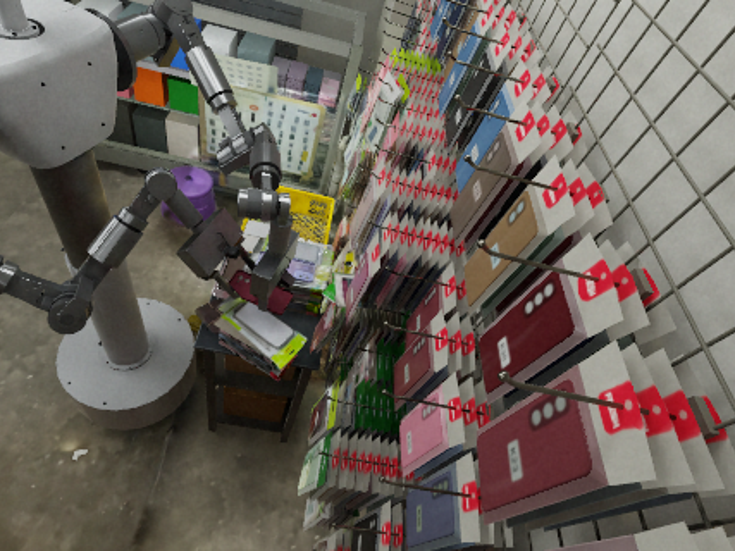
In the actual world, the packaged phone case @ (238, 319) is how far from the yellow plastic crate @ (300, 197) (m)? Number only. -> 0.769
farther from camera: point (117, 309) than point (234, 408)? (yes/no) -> No.
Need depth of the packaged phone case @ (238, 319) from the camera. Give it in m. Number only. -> 1.136
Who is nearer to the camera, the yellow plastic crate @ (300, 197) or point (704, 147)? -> point (704, 147)
